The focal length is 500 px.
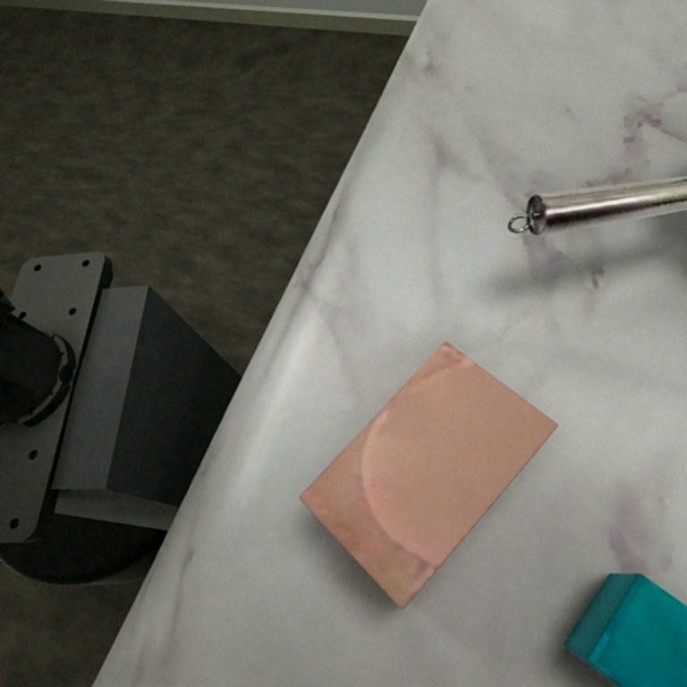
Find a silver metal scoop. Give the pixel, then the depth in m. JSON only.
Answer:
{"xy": [657, 199], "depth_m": 0.240}

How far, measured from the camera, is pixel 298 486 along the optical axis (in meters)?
0.273

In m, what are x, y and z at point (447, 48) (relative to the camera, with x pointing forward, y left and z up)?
(0.397, -0.083, 0.235)

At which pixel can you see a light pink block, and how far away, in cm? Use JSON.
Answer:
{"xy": [466, 431], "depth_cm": 21.3}

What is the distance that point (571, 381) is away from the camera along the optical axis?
27.1 centimetres

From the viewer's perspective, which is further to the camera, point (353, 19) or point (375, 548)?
point (353, 19)

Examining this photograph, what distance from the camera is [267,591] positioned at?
0.254 metres

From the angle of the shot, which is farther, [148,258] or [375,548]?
[148,258]

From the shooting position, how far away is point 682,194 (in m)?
0.241

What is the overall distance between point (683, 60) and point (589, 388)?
0.854 ft

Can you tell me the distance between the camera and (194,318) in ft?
3.967

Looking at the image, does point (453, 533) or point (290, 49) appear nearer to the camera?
point (453, 533)

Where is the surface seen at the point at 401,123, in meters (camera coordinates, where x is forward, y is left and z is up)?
(0.373, -0.043, 0.164)

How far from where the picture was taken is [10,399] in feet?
0.962

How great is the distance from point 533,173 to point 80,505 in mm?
409

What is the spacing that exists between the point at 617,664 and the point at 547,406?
4.70 inches

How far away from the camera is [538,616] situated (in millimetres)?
229

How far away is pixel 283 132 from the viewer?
142.0 cm

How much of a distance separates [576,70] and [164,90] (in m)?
1.564
